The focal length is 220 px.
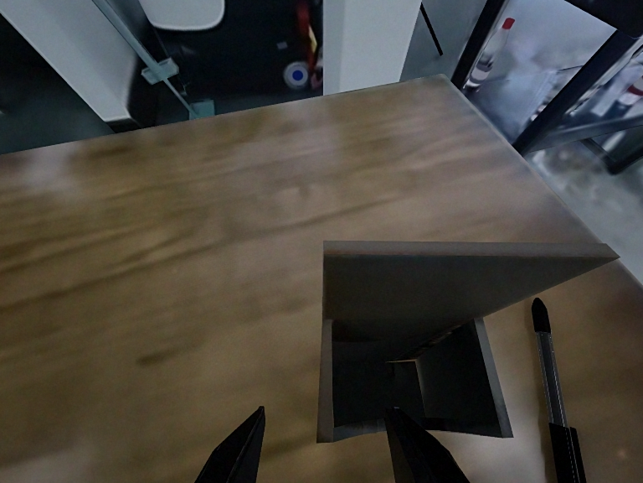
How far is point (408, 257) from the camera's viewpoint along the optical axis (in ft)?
0.20

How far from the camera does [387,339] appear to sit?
0.14 meters

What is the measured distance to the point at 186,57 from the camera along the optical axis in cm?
87.5

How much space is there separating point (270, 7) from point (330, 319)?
117.4 centimetres

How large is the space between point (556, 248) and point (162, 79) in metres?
1.13

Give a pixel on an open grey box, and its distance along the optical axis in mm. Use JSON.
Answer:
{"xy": [451, 345], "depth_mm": 130}

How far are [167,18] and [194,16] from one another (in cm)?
9.2

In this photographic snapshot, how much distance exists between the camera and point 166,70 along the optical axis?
0.78 meters

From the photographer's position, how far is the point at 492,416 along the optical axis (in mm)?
96

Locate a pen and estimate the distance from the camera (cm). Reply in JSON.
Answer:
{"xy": [547, 363], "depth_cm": 17.8}

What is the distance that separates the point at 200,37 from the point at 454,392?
1.23 metres

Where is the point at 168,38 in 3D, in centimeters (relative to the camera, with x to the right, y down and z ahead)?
(-56.9, -75.7, 82.4)

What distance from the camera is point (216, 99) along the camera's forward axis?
1.03 m

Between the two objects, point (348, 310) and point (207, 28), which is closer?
point (348, 310)

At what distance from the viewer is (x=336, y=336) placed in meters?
0.13

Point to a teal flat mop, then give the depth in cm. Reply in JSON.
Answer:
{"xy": [162, 69], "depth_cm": 77.1}

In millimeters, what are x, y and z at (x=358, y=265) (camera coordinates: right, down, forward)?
(11, 7, 65)

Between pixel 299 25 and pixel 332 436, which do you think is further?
pixel 299 25

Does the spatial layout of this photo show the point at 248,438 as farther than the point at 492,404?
No

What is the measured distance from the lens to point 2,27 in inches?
38.45
